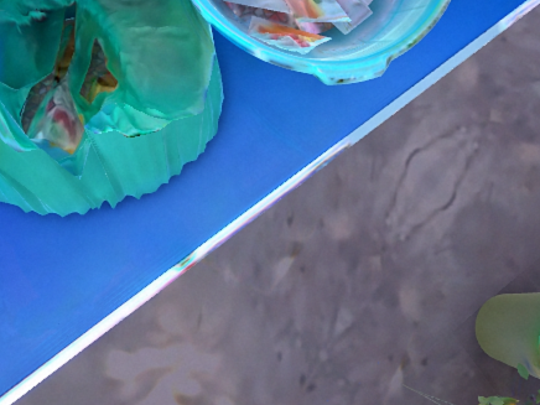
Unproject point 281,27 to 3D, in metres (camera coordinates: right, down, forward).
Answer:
(0.012, -0.182, 0.722)

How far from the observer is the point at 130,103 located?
62.5 cm

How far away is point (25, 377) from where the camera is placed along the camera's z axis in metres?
0.69

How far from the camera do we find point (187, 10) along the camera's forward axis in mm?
690

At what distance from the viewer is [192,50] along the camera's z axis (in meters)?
0.69

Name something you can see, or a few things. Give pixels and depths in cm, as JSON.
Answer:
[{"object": "green plastic bag", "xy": [148, 124], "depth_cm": 62.6}]

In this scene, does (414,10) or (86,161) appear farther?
(414,10)

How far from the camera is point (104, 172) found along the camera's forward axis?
2.144ft

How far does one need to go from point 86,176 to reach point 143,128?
2.96 inches

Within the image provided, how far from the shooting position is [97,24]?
659 millimetres

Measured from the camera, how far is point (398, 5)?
0.76 metres

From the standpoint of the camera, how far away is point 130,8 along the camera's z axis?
67.4cm

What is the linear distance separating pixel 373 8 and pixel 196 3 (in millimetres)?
228

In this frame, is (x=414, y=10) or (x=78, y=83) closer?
(x=78, y=83)

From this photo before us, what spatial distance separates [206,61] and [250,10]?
8.8 cm

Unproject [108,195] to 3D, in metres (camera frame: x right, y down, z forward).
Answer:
(-0.158, -0.007, 0.677)

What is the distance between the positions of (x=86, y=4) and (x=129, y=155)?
15.5 cm

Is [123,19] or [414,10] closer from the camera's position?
[123,19]
